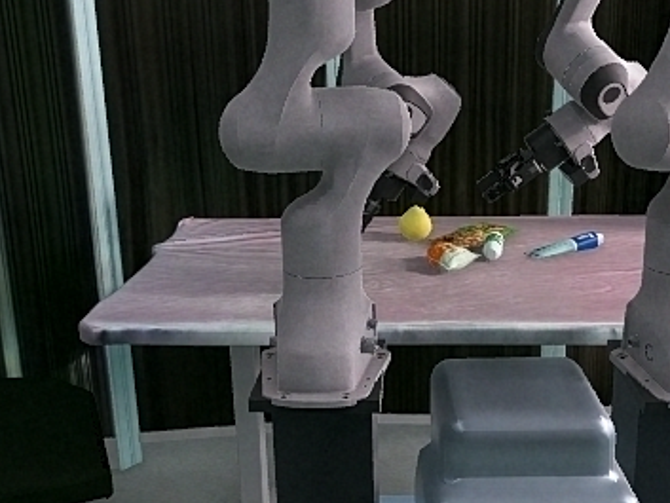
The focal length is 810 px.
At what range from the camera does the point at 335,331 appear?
106.6cm

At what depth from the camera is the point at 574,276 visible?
1532 millimetres

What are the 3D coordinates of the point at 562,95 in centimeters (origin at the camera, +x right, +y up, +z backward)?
(58.8, 40.1, -206.3)

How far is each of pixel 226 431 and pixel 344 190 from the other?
1458mm

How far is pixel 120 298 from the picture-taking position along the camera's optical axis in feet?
4.915

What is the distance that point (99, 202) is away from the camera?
2.114 meters

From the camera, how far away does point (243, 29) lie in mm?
2054

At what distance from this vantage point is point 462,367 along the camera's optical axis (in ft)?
3.573

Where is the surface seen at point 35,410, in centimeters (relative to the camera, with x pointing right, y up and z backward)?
(-60.8, -32.3, -167.6)

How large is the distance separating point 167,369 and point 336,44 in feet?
4.869

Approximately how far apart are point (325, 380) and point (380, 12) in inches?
50.56

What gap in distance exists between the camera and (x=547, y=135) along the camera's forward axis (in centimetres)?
137.5

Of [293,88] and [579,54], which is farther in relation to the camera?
[579,54]

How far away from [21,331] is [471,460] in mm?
1620

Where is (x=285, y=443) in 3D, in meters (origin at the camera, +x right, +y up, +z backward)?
(-0.068, -0.269, -1.148)

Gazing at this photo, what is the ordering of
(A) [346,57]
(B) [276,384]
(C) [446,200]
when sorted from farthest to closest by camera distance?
(C) [446,200] → (A) [346,57] → (B) [276,384]

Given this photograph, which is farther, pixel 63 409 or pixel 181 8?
pixel 181 8

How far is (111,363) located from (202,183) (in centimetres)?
55.2

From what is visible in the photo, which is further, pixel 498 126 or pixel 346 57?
pixel 498 126

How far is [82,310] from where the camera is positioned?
2.195m

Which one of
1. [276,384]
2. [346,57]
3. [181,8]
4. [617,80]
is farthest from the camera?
[181,8]

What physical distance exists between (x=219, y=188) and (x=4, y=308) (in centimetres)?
65.9

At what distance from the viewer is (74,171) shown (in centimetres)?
209.4
